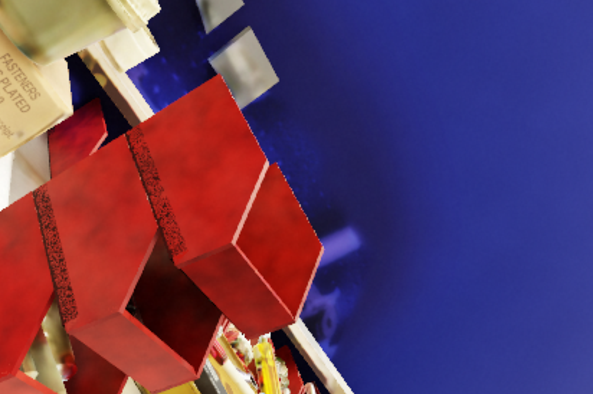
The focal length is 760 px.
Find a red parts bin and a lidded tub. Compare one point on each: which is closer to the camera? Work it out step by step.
Red parts bin: at (154, 342), depth ≈ 45.6 cm
Lidded tub: at (77, 15), depth ≈ 56.4 cm
Depths: 45.6 < 56.4
Answer: red parts bin
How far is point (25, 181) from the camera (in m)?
0.742
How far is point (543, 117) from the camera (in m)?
1.044
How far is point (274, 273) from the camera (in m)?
0.511
